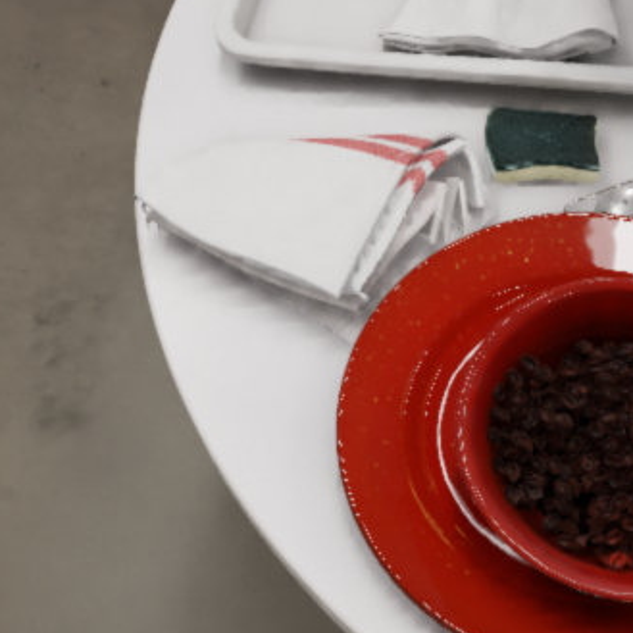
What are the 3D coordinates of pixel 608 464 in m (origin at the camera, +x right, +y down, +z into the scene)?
(0.144, 0.073, 0.525)

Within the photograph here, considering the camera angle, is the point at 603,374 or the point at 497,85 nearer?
the point at 603,374

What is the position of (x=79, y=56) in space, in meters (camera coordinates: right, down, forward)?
(-0.393, -0.431, 1.772)

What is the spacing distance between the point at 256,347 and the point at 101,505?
0.824 metres

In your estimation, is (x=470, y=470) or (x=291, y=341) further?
(x=291, y=341)

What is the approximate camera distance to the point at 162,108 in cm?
71.7

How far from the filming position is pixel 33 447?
1426 millimetres

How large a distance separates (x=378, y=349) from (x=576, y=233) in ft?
0.434

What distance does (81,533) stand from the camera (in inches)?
53.41

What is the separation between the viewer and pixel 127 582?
1318 millimetres

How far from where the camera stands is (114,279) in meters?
1.543

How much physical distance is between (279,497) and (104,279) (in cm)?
102.6

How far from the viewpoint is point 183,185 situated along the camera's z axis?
630 millimetres

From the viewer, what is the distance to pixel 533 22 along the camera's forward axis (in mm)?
671

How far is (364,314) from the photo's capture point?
0.614 metres

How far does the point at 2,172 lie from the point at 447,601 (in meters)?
1.334

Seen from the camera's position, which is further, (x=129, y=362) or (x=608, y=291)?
(x=129, y=362)
